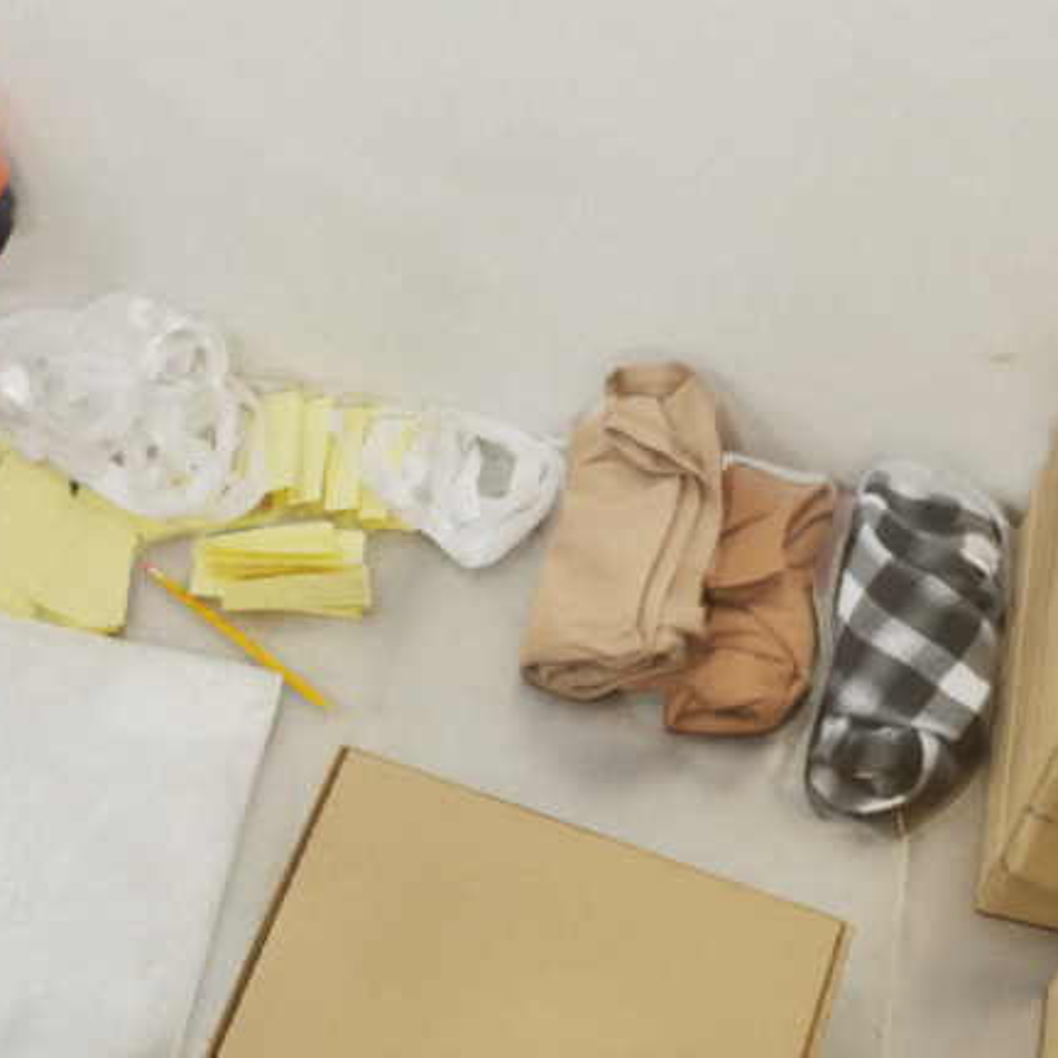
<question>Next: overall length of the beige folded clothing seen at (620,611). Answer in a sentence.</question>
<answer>I'd say 0.26 m.</answer>
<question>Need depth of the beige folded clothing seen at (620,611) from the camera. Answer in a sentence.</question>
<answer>The depth is 1.89 m.</answer>
